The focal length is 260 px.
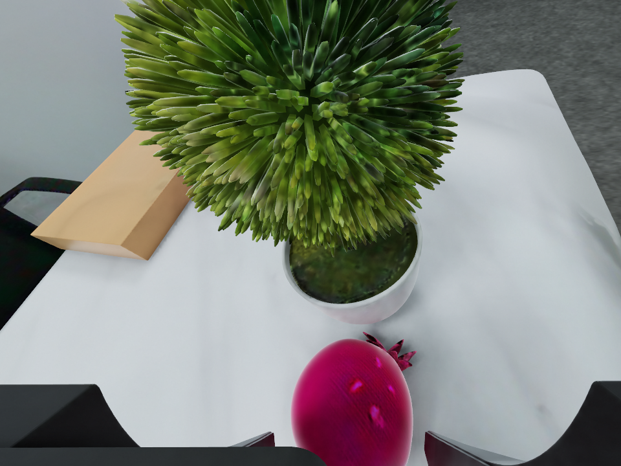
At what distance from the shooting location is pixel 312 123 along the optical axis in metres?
0.075

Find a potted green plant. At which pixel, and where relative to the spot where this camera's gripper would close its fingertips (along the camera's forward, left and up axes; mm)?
(315, 93), offset (-59, 18, 138)

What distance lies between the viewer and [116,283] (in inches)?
14.19

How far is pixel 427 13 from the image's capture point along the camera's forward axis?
7.1cm

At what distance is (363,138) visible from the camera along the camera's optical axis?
0.068 metres

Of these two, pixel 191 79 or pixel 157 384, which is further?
pixel 157 384

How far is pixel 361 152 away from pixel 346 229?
0.093ft

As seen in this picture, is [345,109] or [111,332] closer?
[345,109]

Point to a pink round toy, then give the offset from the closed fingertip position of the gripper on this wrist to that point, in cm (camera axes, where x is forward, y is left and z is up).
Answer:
[371,417], offset (0.1, -1.1, 0.9)

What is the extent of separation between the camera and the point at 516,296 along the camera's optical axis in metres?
0.187

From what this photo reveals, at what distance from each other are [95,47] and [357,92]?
1.511 metres

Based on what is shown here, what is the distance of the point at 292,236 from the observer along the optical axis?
113mm

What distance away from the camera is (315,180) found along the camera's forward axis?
7.5 centimetres

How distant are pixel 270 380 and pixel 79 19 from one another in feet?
4.889

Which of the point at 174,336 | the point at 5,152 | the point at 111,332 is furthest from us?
the point at 5,152

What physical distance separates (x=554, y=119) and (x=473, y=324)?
284 mm

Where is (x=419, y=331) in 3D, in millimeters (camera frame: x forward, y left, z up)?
(201, -91, -80)

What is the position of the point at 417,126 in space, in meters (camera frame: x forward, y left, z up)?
(0.071, -0.031, 0.030)

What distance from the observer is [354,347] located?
15.9 centimetres
